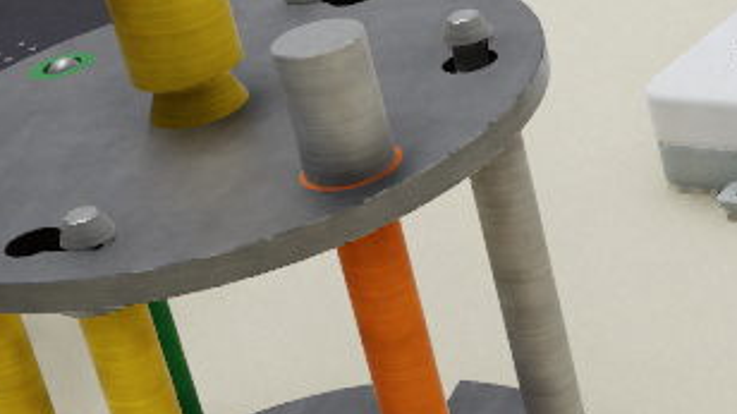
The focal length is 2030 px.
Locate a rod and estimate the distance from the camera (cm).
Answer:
[386,288], 34.8 cm

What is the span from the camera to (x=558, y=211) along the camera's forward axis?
58.4 centimetres

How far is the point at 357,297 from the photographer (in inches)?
13.81

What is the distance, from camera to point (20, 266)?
0.340 meters

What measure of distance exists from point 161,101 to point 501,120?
6.9 centimetres

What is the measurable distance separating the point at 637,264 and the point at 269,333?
0.102 meters

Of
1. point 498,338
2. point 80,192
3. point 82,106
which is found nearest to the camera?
point 80,192

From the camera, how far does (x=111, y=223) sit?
0.342m

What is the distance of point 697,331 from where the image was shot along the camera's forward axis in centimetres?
50.6

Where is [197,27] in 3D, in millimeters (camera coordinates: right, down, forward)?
(-31, -33, 371)

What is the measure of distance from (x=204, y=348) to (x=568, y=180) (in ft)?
0.398

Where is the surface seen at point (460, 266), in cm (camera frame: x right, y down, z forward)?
(2.6, 1.7, 56.8)

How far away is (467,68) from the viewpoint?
385 mm

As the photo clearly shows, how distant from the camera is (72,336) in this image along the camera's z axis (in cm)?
58.6

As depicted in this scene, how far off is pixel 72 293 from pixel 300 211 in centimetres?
3.9

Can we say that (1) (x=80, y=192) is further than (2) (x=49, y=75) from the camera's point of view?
No

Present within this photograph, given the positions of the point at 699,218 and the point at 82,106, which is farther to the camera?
the point at 699,218

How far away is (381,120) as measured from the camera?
1.109 feet
